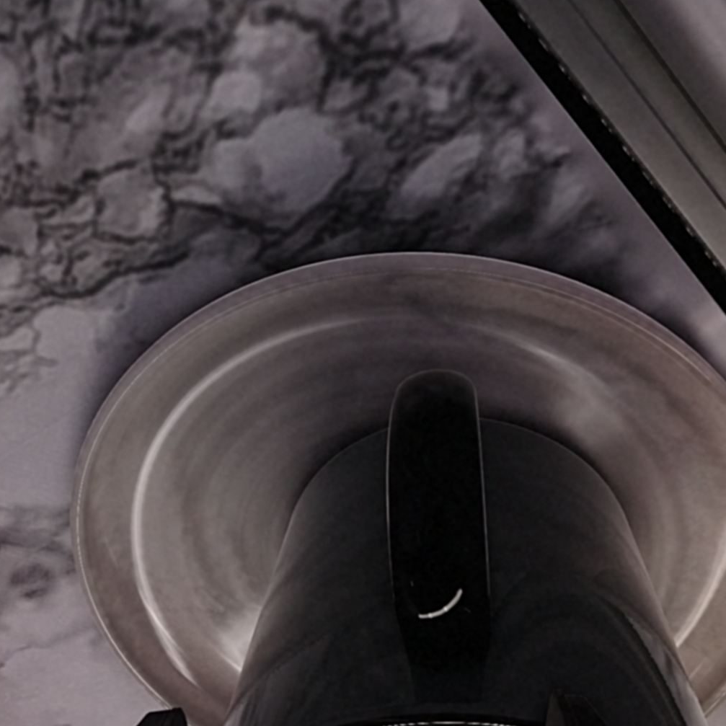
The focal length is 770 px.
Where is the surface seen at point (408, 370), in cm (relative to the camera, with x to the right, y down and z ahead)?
(1.1, 0.2, 18.4)

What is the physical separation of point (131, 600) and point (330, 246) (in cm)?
12.1

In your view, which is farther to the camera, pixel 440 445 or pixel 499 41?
pixel 499 41

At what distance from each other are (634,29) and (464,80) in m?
0.066

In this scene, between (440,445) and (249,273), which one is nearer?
(440,445)

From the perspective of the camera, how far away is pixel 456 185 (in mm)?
170

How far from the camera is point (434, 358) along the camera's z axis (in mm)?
182

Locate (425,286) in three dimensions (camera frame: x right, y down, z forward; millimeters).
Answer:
(14, -17, 171)

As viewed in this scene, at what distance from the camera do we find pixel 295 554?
6.52 inches

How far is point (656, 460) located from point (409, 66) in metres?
0.110

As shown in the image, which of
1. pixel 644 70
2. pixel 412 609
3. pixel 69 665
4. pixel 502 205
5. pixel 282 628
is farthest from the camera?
pixel 69 665

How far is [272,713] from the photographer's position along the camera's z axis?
12.2 cm

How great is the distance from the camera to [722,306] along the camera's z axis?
27.0cm

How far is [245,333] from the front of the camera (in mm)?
181

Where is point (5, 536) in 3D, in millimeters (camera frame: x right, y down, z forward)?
(-107, 52, 232)

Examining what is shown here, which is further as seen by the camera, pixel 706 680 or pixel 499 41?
pixel 706 680

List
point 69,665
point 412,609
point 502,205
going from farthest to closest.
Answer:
point 69,665
point 502,205
point 412,609

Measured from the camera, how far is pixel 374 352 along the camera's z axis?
18.3 cm

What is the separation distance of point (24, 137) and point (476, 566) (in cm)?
13.9

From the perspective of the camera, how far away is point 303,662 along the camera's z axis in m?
0.128

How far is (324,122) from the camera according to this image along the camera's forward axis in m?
0.167

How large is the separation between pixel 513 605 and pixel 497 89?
0.103 m
